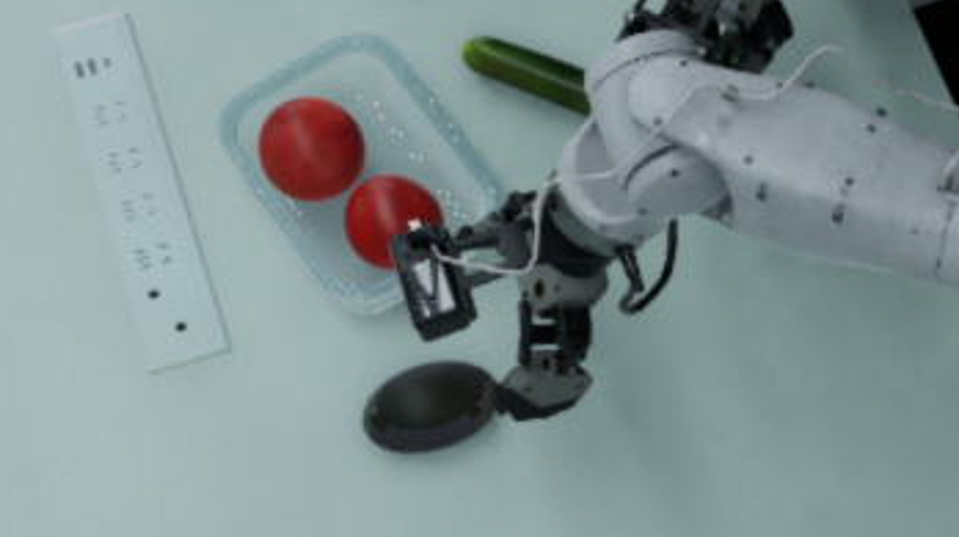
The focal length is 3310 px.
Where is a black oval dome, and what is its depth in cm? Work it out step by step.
Location: (439, 408)
Edges: (428, 364), (428, 451)
Apparent span = 451 − 364 = 87 px
Actual span ≈ 6.1 cm
Distance = focal length × actual span ÷ apparent span = 3310 × 6.1 ÷ 87 = 232.1 cm
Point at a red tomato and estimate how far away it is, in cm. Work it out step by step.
Location: (321, 147)
Edges: (259, 148), (366, 148)
Apparent span = 366 − 259 = 107 px
Actual span ≈ 7.7 cm
Distance = focal length × actual span ÷ apparent span = 3310 × 7.7 ÷ 107 = 238.2 cm
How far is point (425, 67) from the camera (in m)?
2.483
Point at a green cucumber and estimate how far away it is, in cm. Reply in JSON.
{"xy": [544, 86], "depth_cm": 244.9}
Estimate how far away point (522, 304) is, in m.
2.150
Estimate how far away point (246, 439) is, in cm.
231.7
